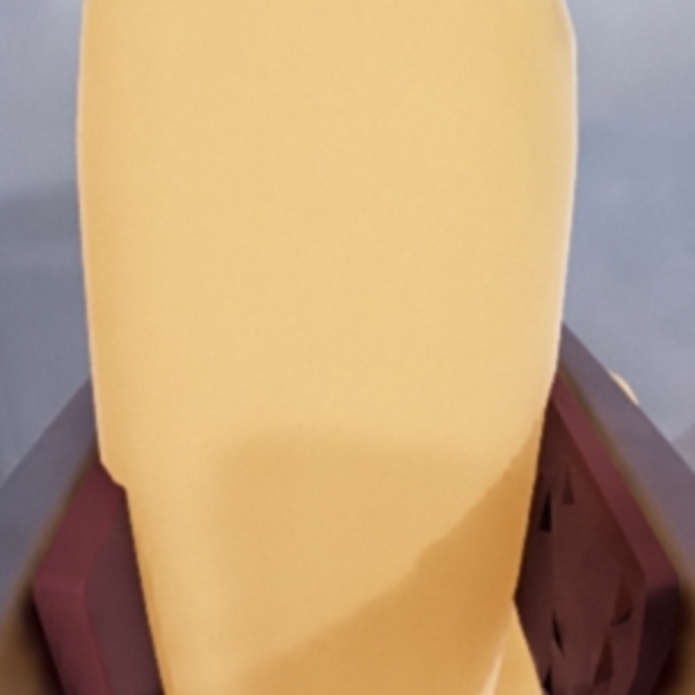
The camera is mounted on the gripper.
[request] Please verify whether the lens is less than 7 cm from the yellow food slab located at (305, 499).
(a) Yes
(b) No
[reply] a
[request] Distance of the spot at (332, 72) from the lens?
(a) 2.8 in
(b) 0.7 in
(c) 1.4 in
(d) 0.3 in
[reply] c
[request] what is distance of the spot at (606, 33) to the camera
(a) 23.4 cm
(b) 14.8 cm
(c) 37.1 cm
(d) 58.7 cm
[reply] b
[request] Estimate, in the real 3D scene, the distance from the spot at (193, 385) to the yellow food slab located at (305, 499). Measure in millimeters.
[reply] 10 mm
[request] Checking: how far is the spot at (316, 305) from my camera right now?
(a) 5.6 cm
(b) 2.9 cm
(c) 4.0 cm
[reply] c
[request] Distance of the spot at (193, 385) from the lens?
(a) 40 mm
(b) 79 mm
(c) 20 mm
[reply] a
